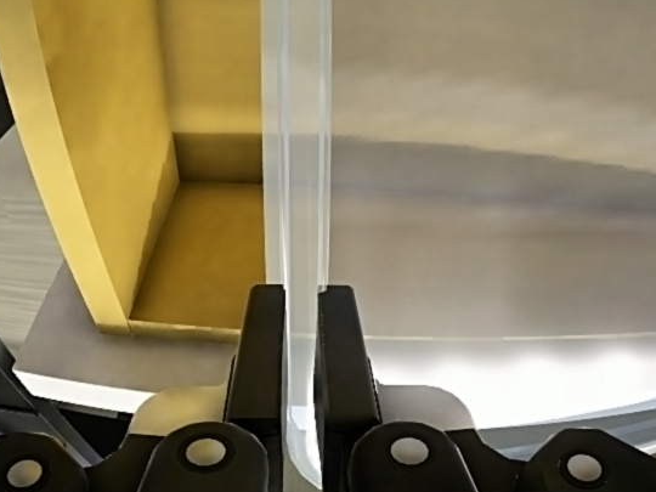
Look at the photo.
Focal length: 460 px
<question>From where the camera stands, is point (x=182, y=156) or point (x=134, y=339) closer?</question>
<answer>point (x=134, y=339)</answer>
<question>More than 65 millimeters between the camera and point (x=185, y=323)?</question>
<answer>yes</answer>
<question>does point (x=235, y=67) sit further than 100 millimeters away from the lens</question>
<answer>yes</answer>
